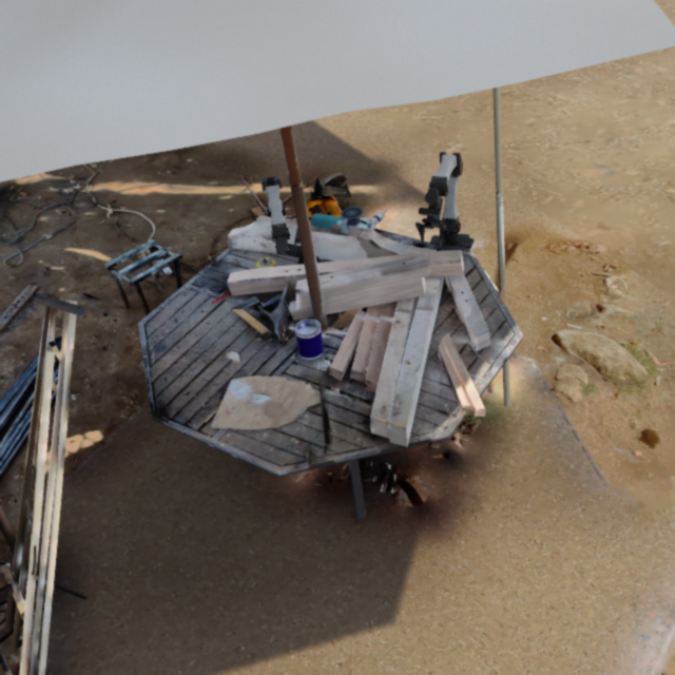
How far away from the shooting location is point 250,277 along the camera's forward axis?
14.805 ft

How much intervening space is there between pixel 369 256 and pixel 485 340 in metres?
0.810

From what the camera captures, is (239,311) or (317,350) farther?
(239,311)

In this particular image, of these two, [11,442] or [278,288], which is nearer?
[278,288]

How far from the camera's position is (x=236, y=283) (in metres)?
4.531

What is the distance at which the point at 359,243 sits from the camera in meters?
4.603

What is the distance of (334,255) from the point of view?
4703mm

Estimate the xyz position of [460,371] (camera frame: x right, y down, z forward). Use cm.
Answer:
(48.2, 13.4, 395.6)

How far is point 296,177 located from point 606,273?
7.563ft

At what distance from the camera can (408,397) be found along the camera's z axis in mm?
3770

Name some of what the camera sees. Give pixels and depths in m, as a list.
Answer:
- metal stand (122,274): 5.565 m
- brown cardboard sheet (270,401): 3.982 m
- pale wooden beam (422,331): 4.064 m
- light wooden beam (273,280): 4.490 m

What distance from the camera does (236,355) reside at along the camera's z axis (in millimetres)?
4236

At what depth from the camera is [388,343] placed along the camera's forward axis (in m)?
4.043

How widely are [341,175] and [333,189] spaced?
105mm

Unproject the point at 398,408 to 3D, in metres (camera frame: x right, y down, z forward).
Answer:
(0.224, 0.263, 3.728)

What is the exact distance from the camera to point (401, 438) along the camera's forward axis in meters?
3.696

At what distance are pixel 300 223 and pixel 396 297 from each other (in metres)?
0.553
